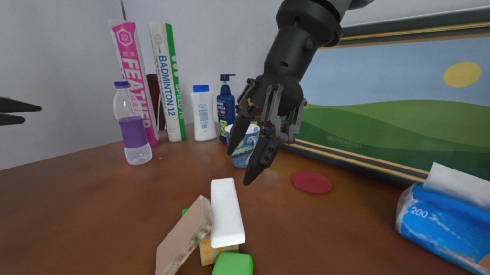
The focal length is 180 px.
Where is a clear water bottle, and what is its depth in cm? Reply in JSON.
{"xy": [140, 149], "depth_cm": 50.6}
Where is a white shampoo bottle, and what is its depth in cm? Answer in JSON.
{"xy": [201, 112], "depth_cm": 64.2}
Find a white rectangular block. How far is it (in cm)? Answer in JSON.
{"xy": [227, 212], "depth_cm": 25.7}
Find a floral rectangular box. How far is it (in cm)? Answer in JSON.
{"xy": [168, 262], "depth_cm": 22.4}
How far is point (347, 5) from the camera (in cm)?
18.1
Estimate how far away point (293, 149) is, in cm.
56.2
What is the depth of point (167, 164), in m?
0.519
